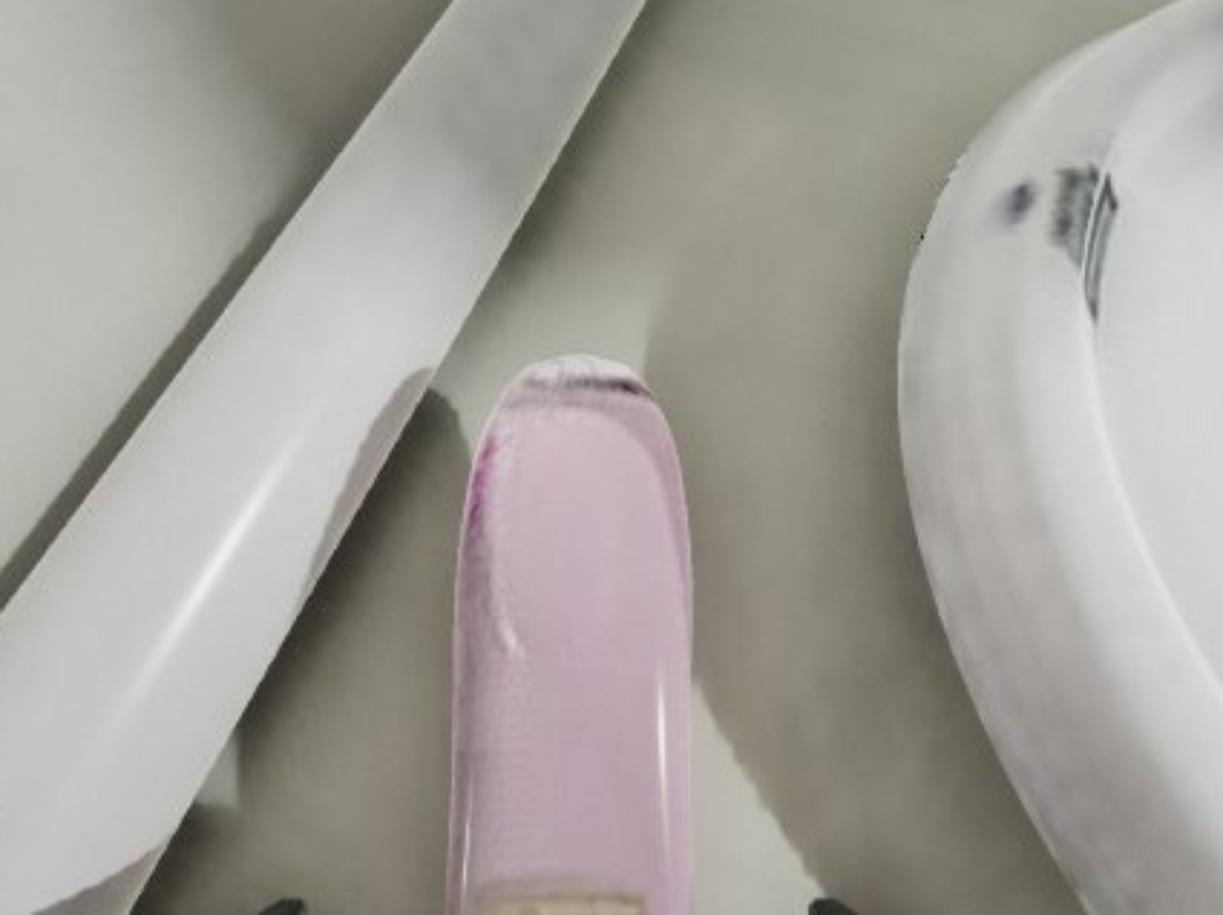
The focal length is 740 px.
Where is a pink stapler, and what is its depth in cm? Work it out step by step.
Position in the image: (585, 778)
Edges: (452, 818), (689, 818)
Size in the image = 689 - 452 = 237 px
Physical size ≈ 2.4 cm
Depth = focal length × physical size / size in the image = 740 × 2.4 / 237 = 7.5 cm
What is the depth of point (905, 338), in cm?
11.3
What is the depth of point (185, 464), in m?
0.10
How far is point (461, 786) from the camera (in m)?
0.07
